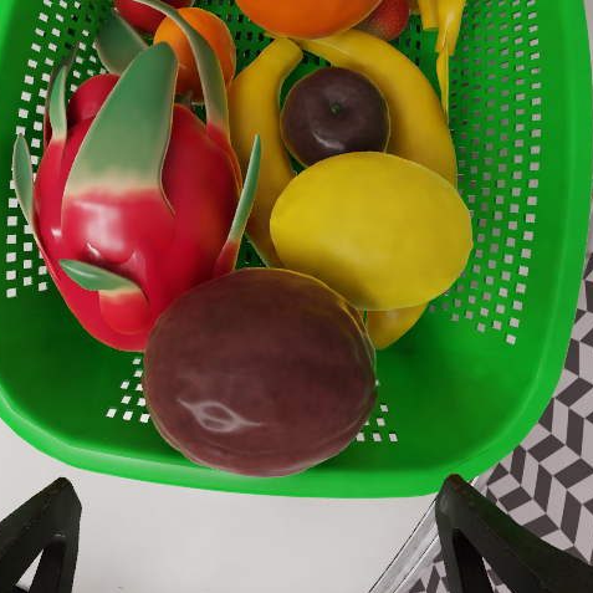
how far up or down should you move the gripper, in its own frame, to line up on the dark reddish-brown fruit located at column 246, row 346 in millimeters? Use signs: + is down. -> -29
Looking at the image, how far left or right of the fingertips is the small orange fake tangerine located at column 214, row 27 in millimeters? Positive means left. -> 21
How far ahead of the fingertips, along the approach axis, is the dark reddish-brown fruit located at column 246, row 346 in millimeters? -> 30
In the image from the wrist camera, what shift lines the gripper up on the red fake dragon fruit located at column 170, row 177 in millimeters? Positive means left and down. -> 30, -69
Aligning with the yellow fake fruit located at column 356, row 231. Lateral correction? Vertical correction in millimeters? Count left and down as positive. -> -33, -51
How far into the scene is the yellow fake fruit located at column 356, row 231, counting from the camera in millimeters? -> 134
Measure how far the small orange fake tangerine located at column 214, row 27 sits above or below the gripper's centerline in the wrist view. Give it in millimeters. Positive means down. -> -134
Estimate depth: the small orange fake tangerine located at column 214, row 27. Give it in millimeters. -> 161
